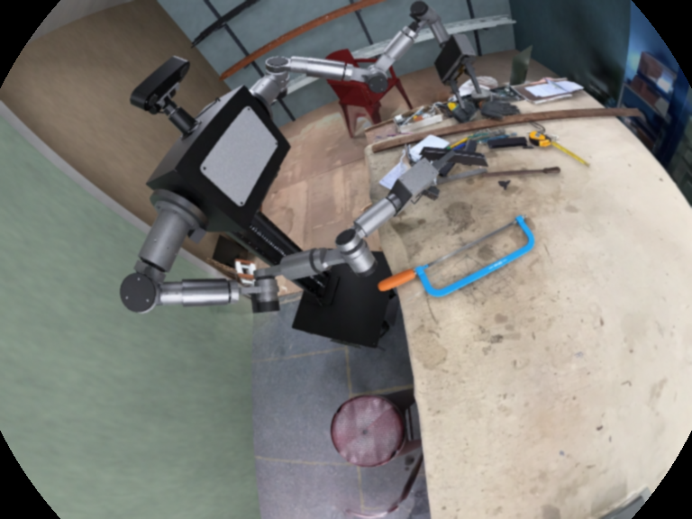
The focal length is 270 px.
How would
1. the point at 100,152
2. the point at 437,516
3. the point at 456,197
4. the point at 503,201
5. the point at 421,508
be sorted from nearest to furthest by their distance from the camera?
the point at 437,516 < the point at 503,201 < the point at 456,197 < the point at 421,508 < the point at 100,152

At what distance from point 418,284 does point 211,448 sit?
5.018 ft

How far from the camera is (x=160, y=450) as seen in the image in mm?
872

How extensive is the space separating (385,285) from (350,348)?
969 millimetres

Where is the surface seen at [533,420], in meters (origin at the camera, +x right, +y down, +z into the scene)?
(0.437, 0.374, 0.429)

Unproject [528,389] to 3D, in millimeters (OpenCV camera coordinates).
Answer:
(430, 307, 471)

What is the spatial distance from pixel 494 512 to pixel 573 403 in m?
0.321

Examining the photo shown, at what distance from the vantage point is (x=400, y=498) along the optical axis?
100.7 cm

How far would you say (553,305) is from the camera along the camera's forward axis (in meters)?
0.528

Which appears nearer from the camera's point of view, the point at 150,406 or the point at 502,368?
the point at 502,368

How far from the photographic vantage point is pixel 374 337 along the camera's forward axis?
3.919 feet

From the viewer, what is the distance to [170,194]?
0.437 metres

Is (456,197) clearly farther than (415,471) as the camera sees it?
No

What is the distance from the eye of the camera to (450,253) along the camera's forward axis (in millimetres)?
704

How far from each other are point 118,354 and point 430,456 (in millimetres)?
1365

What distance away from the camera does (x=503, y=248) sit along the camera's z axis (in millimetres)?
657

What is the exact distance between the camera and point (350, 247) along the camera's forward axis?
1.689ft
